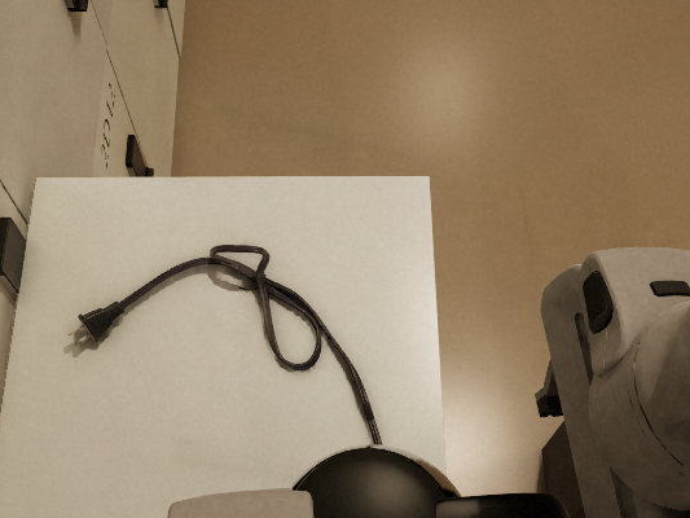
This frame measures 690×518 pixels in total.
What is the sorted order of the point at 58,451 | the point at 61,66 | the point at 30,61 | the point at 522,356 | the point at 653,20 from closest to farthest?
1. the point at 58,451
2. the point at 30,61
3. the point at 61,66
4. the point at 522,356
5. the point at 653,20

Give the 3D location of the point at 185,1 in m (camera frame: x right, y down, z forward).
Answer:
(-0.339, -0.548, 2.035)

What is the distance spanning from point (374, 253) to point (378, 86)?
3.524 ft

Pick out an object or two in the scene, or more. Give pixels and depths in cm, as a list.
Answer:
- black power cord [105,319]: 87.6 cm

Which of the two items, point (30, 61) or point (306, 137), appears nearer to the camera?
point (30, 61)

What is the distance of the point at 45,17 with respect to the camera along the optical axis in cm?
103.2

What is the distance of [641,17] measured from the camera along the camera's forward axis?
2035 mm

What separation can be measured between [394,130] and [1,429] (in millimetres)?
1196

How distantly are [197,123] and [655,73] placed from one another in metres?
0.950

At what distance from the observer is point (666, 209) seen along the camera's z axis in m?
1.828

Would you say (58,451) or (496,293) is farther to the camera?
(496,293)

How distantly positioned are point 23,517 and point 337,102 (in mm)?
1260

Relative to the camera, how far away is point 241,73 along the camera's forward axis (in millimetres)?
1955

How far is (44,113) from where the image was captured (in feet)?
3.358

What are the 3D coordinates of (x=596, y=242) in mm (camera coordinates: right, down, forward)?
(475, -31, 1794)

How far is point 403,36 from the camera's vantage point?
6.569 ft

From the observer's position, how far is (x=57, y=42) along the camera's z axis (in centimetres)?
107.5

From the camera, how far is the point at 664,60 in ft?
6.513
